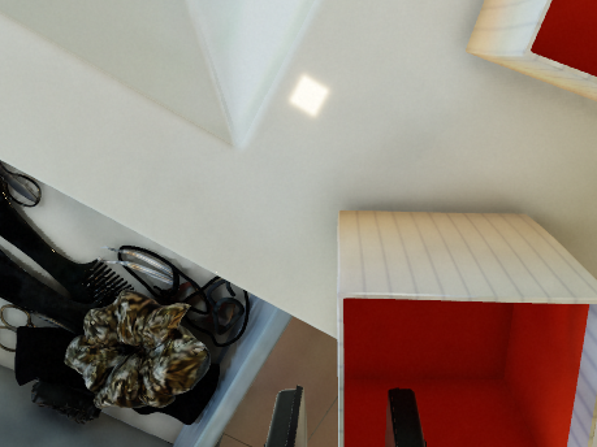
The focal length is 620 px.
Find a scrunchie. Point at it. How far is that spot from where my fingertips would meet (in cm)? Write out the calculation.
Where the fingertips would meet: pixel (345, 422), depth ≈ 16.1 cm
Scrunchie: pixel (148, 321), depth ≈ 49.3 cm
Forward = object depth - fingertip depth = 49.3 - 16.1 = 33.2 cm
Right of the fingertips ≈ -15.6 cm
Down from the fingertips ≈ -1.4 cm
Distance = √(forward² + right² + down²) = √(33.2² + (-15.6)² + (-1.4)²) = 36.7 cm
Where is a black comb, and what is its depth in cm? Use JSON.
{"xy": [33, 294], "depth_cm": 52.7}
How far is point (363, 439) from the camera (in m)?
0.22
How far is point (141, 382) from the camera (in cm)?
49.5
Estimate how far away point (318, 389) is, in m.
1.29
